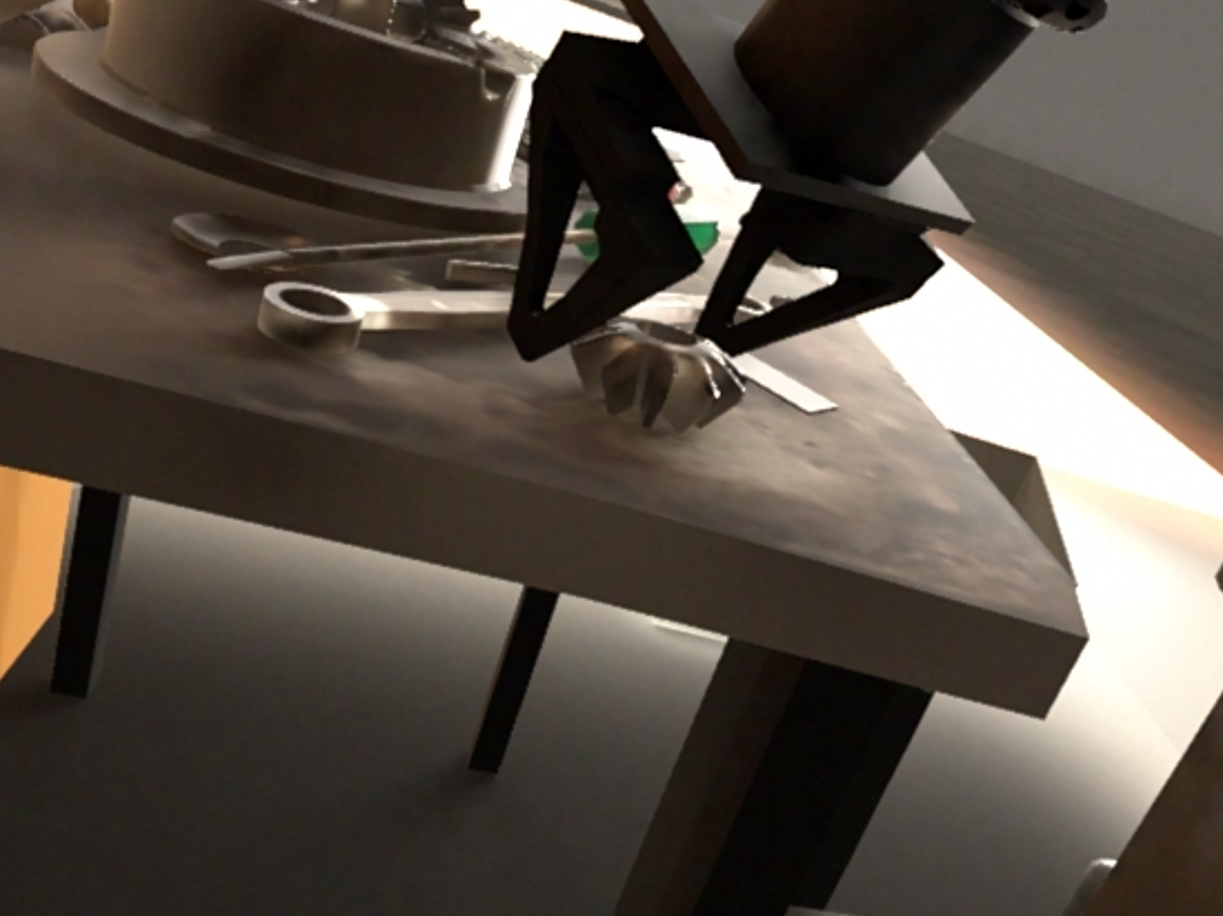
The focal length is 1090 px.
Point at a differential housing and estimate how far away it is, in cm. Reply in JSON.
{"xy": [441, 150], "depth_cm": 43.0}
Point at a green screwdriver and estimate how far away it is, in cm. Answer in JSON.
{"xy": [370, 254], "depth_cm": 36.6}
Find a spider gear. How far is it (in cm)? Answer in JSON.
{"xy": [650, 383], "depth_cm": 32.6}
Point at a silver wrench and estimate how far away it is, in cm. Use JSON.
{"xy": [299, 327], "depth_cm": 29.8}
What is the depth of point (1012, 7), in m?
0.261
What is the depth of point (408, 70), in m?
0.405
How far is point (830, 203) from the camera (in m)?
0.276
